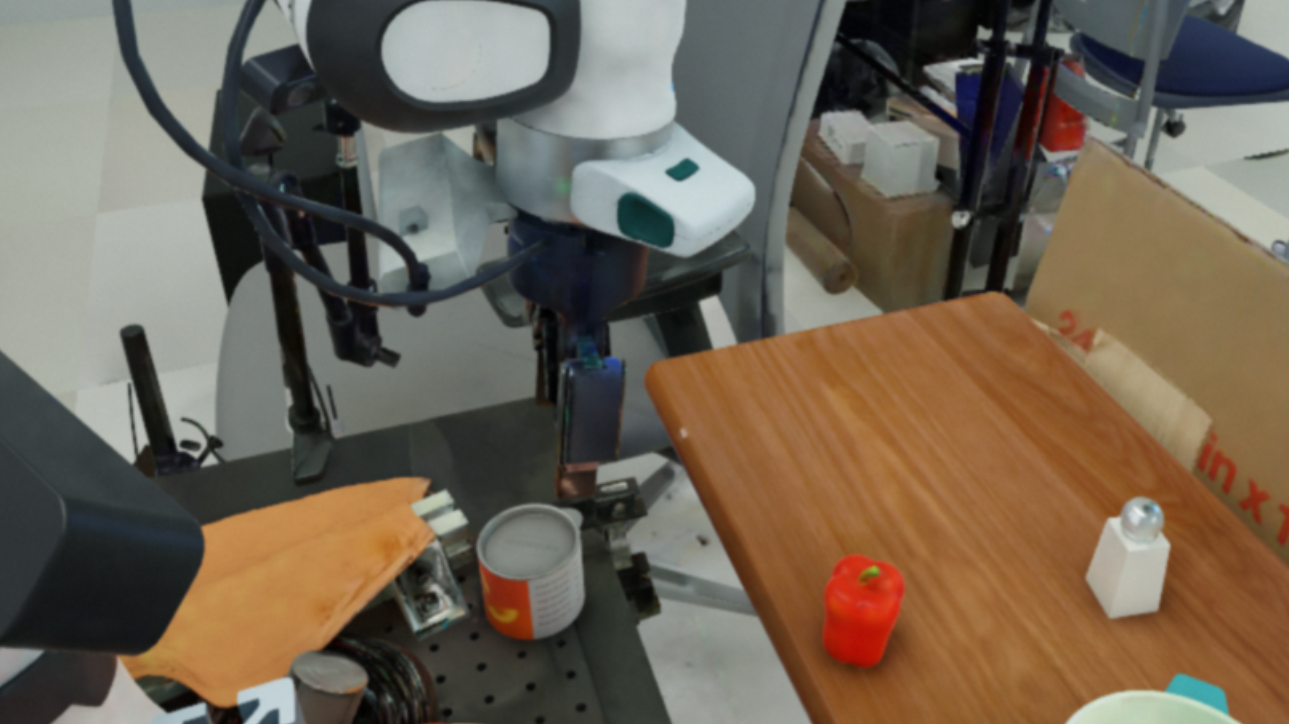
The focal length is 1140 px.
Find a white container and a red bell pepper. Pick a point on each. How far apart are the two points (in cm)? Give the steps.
White container: pixel (1131, 567), depth ~ 70.8 cm
Red bell pepper: pixel (853, 628), depth ~ 66.5 cm
Gap in the image plane ~ 17.7 cm
Depth gap = 70.8 - 66.5 = 4.3 cm
Straight-line distance = sqrt(gap in the image plane**2 + depth gap**2) = sqrt(17.7**2 + 4.3**2) = 18.2 cm
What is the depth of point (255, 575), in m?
0.71
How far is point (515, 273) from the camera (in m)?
0.59
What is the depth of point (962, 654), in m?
0.70
